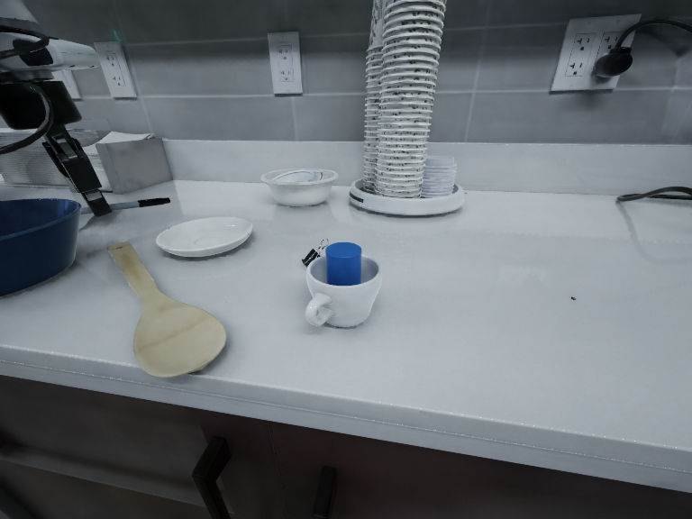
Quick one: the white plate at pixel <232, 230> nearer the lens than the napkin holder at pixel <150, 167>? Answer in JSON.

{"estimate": true}

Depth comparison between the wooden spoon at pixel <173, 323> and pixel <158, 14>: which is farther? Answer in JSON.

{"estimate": "pixel <158, 14>"}

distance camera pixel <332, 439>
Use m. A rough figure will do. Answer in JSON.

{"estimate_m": 0.21}

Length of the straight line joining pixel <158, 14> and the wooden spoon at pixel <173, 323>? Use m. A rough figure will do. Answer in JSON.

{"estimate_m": 0.77}

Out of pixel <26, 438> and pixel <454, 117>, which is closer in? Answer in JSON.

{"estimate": "pixel <26, 438>"}

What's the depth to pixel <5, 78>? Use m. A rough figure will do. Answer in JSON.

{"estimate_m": 0.32}

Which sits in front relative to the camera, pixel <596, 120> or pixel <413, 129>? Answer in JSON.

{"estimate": "pixel <413, 129>"}

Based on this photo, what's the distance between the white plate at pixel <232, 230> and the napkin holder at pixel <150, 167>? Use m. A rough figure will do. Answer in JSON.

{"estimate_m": 0.47}

